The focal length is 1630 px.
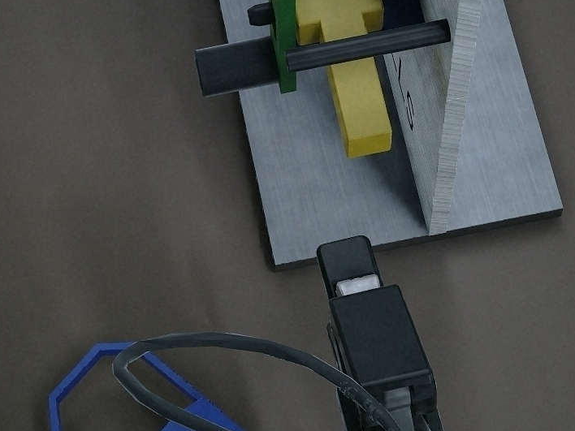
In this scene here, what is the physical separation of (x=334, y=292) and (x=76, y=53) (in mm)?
372

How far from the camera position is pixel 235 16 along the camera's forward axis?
0.94m

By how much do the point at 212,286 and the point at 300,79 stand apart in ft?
0.42

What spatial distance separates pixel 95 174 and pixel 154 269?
68mm

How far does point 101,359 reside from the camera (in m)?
0.88

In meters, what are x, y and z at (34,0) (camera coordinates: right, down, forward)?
(-0.151, -0.128, 0.972)

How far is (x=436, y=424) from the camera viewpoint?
604 millimetres

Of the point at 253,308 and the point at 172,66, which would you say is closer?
the point at 253,308

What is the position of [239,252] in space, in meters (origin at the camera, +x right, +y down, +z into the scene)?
(-0.026, 0.021, 0.905)

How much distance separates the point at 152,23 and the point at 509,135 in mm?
221

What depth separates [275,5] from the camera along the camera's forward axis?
28.31 inches

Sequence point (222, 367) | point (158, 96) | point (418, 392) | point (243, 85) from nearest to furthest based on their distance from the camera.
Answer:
point (418, 392)
point (243, 85)
point (222, 367)
point (158, 96)

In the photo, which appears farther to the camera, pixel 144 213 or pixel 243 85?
pixel 144 213

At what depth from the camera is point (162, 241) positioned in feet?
2.98

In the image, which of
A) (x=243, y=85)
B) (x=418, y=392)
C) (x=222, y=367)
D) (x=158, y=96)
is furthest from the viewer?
(x=158, y=96)

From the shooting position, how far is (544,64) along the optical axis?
943 millimetres

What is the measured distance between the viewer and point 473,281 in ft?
2.93

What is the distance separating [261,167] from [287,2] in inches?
8.43

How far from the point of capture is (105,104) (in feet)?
3.10

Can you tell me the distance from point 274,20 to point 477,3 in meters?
0.12

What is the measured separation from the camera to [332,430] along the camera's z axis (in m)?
0.86

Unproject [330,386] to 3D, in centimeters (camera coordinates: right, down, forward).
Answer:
(2.3, 9.2, 87.4)

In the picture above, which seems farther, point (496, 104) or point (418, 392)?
point (496, 104)
